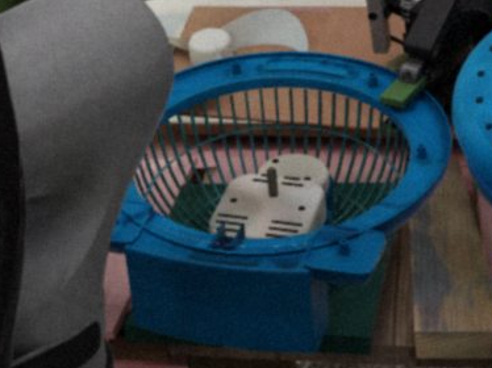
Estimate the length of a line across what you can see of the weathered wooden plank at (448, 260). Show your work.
True size ≈ 6.0 cm
Edges: (411, 263), (485, 258)
Size in pixels = √((485 - 411)² + (263 - 258)²) = 74 px
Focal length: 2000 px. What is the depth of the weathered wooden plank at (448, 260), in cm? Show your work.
Depth = focal length × true size / size in pixels = 2000 × 6.0 / 74 = 162.2 cm
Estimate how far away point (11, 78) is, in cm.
118.5
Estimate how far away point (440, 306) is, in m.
1.609
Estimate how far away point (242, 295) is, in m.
1.527
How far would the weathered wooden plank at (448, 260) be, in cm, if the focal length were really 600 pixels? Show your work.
Depth = focal length × true size / size in pixels = 600 × 6.0 / 74 = 48.6 cm
